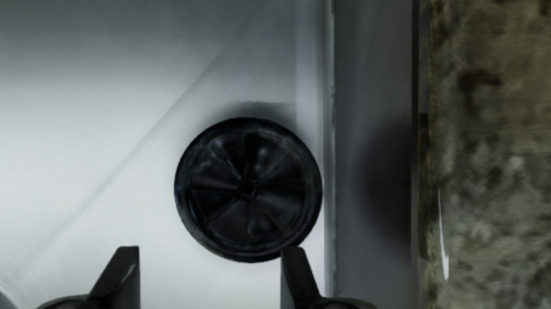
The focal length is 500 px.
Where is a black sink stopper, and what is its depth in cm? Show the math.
Position in the image: (226, 207)
Endpoints: (196, 137), (301, 242)
Apparent span = sqrt((301 - 196)^2 + (242 - 137)^2) = 148 px
Physical span: about 8.8 cm
Distance = focal length * physical span / apparent span = 500 * 8.8 / 148 = 29.7 cm
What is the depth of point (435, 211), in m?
0.167
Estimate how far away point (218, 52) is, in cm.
32.1
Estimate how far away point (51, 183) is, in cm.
33.0
